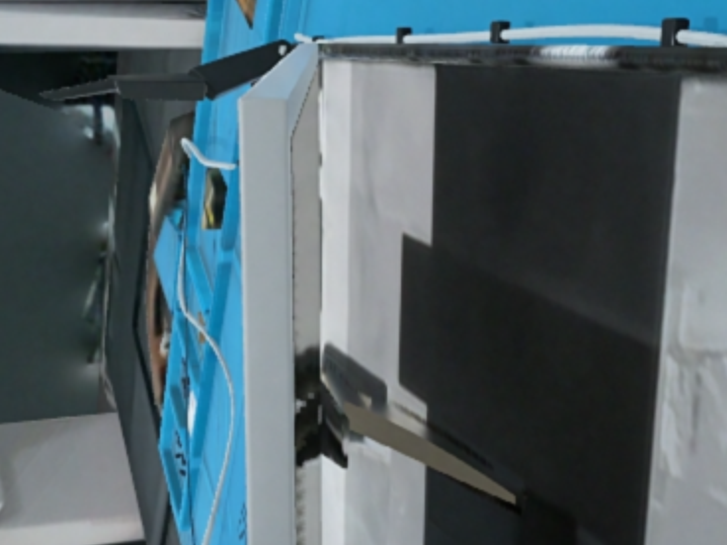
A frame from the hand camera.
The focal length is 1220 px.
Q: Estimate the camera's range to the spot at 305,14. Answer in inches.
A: Approx. 13 in
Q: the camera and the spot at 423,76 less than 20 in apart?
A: Yes
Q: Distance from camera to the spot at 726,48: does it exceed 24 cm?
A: No
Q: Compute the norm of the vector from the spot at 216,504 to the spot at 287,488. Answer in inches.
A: Approx. 14 in
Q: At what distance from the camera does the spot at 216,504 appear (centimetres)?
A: Approx. 46 cm
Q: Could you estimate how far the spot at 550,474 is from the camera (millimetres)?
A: Approx. 215 mm
